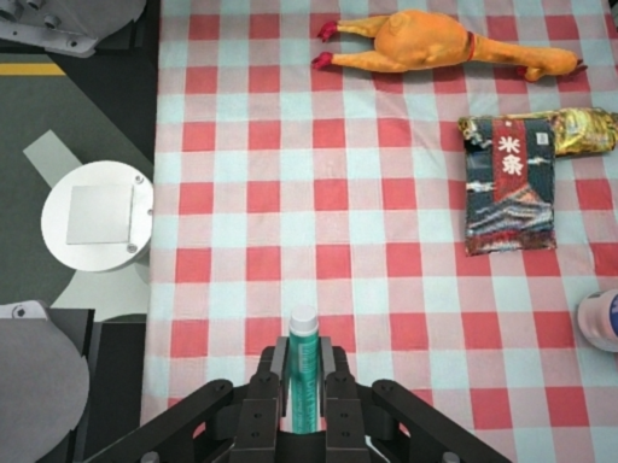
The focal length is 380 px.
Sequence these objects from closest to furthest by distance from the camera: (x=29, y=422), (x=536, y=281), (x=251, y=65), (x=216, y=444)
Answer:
(x=216, y=444)
(x=29, y=422)
(x=536, y=281)
(x=251, y=65)

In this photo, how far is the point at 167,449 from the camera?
12.5 cm

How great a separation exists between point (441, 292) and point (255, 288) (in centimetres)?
21.2

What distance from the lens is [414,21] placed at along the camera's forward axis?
44.7cm

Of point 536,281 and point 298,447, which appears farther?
point 536,281

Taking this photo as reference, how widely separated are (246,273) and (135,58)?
350 mm

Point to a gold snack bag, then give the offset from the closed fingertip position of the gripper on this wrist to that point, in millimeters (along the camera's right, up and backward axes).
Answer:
[571,139], offset (316, 176, -260)

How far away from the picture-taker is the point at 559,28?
0.52 metres

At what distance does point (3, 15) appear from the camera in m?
0.46

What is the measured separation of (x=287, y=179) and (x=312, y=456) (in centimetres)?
37.5

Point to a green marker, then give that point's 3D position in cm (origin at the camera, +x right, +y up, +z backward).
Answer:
(309, 338), at (0.0, -5.2, -18.6)

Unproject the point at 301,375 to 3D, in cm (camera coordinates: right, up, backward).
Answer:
(-0.4, -7.4, -19.8)

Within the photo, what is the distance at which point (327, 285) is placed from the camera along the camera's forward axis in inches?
17.24

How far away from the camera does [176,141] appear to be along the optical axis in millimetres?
478

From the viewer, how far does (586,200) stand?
18.25 inches

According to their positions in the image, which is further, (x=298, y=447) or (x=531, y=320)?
(x=531, y=320)

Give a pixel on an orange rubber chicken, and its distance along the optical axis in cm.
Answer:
[401, 40], 45.2 cm

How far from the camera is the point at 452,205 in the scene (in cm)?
46.1

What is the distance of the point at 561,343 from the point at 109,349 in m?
0.51

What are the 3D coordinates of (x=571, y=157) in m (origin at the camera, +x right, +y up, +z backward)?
(0.327, 0.092, -0.477)
